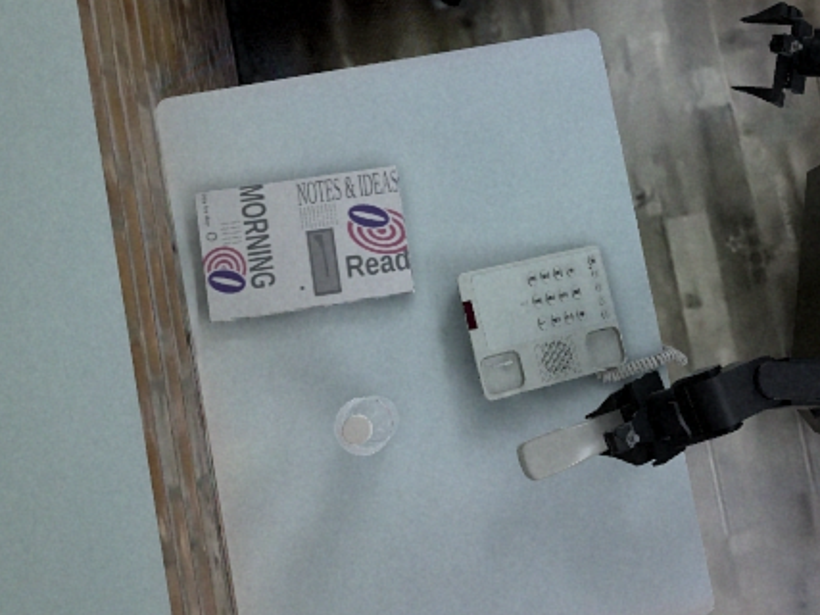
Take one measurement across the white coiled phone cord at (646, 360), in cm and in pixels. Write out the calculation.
Physical span ≈ 11.9 cm
Edges: (595, 373), (681, 352)
Span in the image = √((681 − 595)² + (373 − 352)²) = 89 px
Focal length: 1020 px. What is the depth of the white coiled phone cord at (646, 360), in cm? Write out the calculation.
Distance from the camera = focal length × physical span ÷ span in the image = 1020 × 11.9 ÷ 89 = 136.4 cm
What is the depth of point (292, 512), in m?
1.320
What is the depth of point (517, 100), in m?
1.405
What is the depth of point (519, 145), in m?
1.398
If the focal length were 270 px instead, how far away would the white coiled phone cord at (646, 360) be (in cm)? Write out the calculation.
Distance from the camera = focal length × physical span ÷ span in the image = 270 × 11.9 ÷ 89 = 36.1 cm
